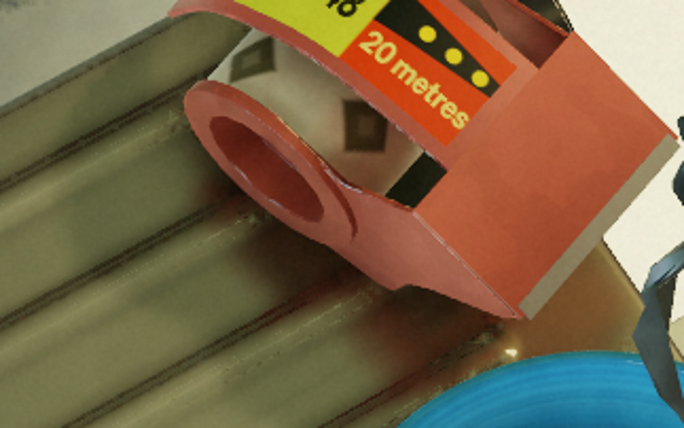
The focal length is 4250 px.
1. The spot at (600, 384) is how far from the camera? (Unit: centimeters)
87.6
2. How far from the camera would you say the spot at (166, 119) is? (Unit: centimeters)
93.8
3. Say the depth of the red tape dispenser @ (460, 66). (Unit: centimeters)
87.8
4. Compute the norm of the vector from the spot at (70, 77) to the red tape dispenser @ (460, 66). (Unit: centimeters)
10.7
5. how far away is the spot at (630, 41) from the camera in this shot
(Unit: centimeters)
122.4
